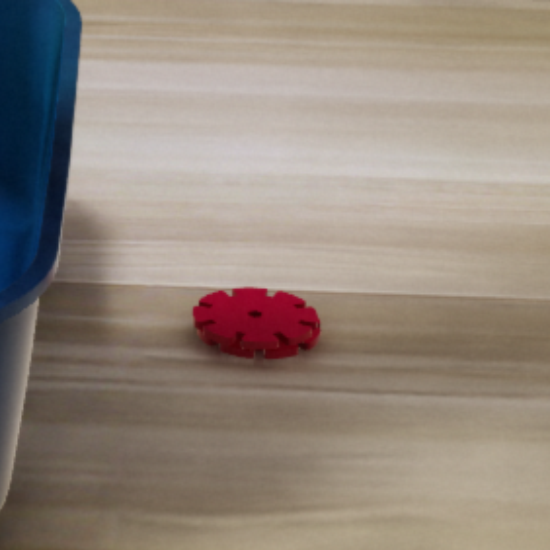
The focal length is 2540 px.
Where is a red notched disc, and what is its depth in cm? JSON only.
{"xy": [223, 326], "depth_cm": 65.4}
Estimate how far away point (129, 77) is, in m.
0.824
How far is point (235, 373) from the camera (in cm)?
64.3
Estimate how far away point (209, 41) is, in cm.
85.2
